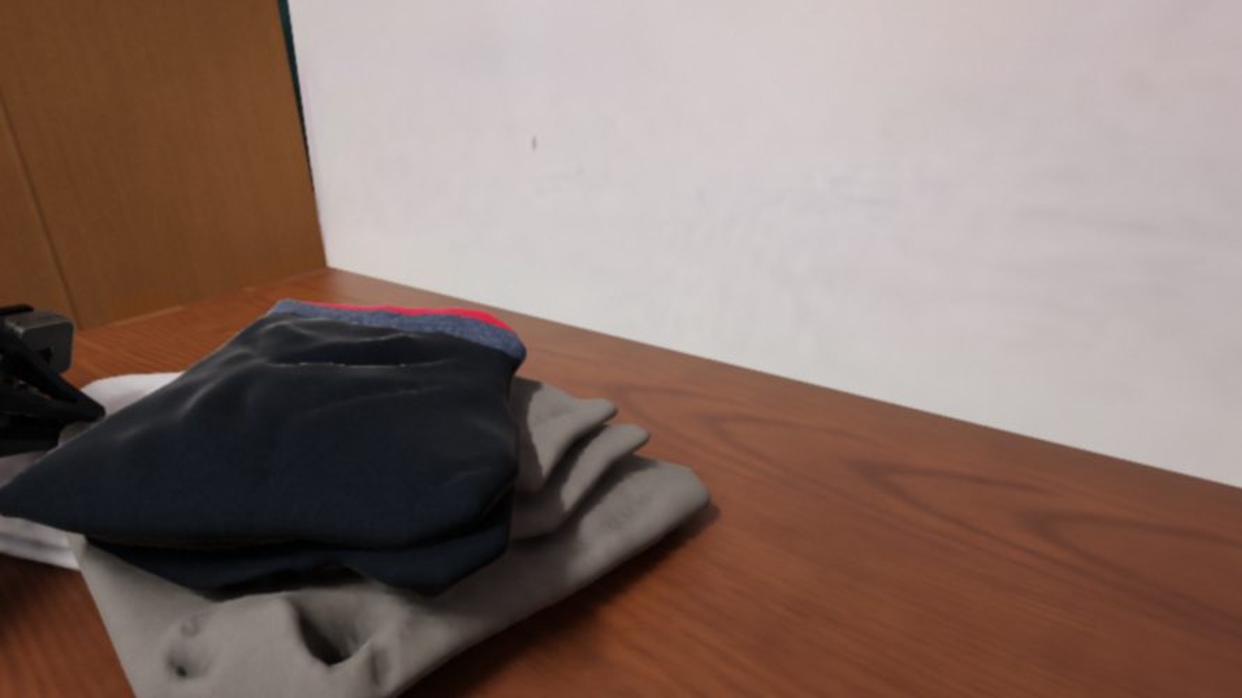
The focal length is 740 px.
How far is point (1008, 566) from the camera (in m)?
0.381
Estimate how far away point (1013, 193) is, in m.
0.461
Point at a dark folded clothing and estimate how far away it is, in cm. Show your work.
Pixel: (376, 446)
Edges: (75, 436), (520, 458)
Apparent size = √((520 - 75)² + (458 - 436)²) = 446 px
Actual size ≈ 19.6 cm
Distance from the camera = focal length · actual size / apparent size = 740 · 19.6 / 446 = 32.5 cm
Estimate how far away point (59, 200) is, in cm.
74.3
